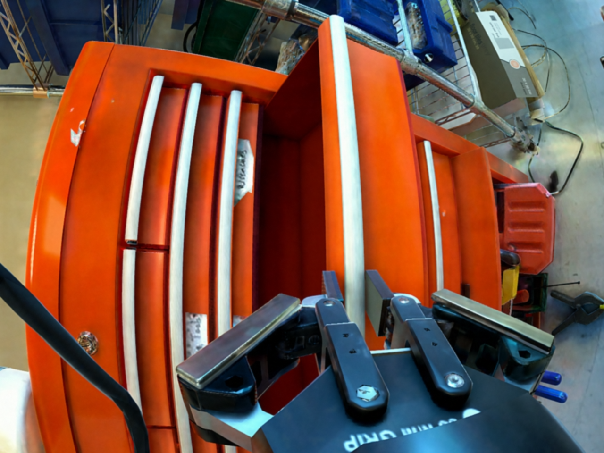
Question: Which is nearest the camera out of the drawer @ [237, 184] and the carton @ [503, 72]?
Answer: the drawer

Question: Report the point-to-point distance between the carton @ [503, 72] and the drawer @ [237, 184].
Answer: 697 millimetres

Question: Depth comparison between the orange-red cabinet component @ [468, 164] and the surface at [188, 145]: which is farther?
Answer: the orange-red cabinet component @ [468, 164]

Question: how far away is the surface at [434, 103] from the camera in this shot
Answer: 760 millimetres

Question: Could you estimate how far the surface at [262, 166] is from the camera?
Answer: 390 millimetres

